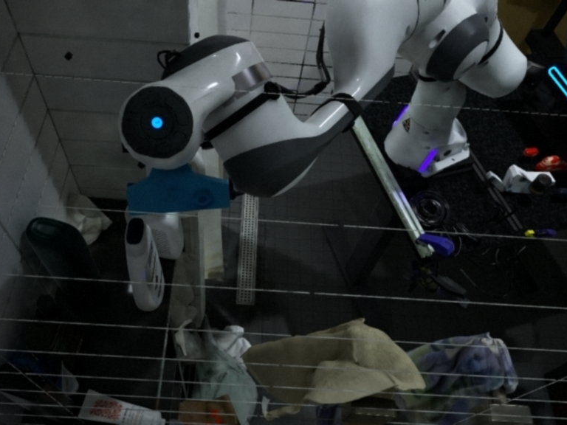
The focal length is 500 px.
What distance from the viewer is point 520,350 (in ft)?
6.437

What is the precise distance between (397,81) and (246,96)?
112.8cm

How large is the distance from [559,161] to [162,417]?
3.872 ft

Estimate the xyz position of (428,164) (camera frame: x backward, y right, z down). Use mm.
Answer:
(-1313, 371, -124)

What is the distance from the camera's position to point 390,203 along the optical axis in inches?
51.49

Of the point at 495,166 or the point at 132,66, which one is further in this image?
the point at 495,166

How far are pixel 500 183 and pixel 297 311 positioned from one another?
0.904m

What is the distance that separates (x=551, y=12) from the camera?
5.893ft

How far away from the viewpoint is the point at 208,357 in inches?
64.95

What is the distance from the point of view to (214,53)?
0.509 m

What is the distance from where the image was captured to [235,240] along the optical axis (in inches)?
80.37

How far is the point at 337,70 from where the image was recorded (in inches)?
25.30

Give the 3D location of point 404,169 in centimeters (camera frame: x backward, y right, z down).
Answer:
(-130.8, 31.0, -11.1)

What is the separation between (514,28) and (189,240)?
1.471 m

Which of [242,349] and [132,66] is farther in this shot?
[242,349]

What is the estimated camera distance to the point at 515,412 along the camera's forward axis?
56.2 cm

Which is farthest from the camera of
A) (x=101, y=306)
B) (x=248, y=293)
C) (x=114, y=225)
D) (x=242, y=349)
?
(x=248, y=293)
